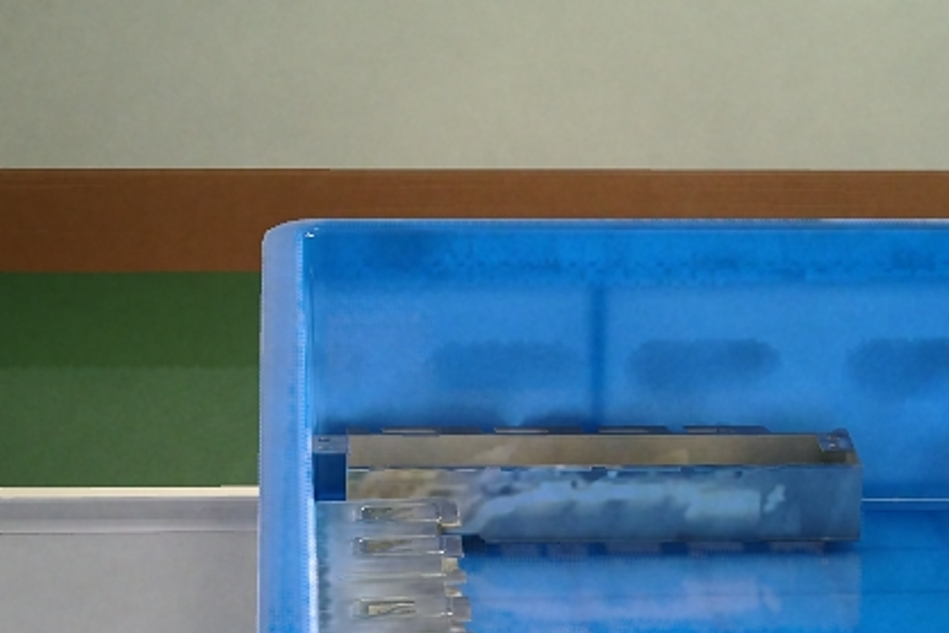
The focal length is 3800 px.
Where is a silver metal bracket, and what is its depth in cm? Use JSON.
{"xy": [822, 499], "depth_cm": 94.0}
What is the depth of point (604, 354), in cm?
96.0
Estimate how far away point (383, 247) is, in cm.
94.5
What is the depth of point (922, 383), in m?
0.97
